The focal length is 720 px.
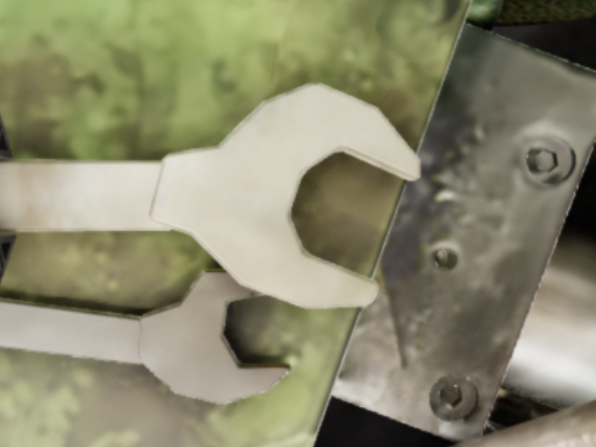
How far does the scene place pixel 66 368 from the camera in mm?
209

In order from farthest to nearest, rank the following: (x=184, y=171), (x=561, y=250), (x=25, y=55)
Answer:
(x=561, y=250), (x=25, y=55), (x=184, y=171)

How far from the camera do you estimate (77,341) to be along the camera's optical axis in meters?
0.203

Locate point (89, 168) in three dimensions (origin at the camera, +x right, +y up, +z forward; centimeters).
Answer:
(-5.2, 1.4, 17.7)

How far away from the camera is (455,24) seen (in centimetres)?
21.6

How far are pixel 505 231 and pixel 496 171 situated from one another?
0.021 meters

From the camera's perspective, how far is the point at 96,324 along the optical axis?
0.203m

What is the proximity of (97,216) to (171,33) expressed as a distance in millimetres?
64

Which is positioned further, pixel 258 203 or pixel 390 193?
pixel 390 193

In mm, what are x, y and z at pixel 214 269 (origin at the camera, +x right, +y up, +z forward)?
(-24, -13, 206)

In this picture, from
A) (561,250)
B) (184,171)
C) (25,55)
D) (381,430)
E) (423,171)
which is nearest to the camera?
(184,171)

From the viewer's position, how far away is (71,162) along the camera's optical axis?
0.177 m

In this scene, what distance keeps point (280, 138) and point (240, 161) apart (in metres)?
0.012

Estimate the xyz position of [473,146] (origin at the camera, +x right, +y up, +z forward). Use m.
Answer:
(0.060, 0.026, 0.253)

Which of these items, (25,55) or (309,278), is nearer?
(309,278)

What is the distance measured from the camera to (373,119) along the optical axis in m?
0.186

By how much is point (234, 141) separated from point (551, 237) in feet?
0.423

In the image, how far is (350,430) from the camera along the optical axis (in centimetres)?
35.6

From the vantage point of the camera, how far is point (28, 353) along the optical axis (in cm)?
20.8

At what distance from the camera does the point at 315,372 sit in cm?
21.5

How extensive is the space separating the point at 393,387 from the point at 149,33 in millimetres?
142

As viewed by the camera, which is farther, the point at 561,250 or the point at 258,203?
the point at 561,250
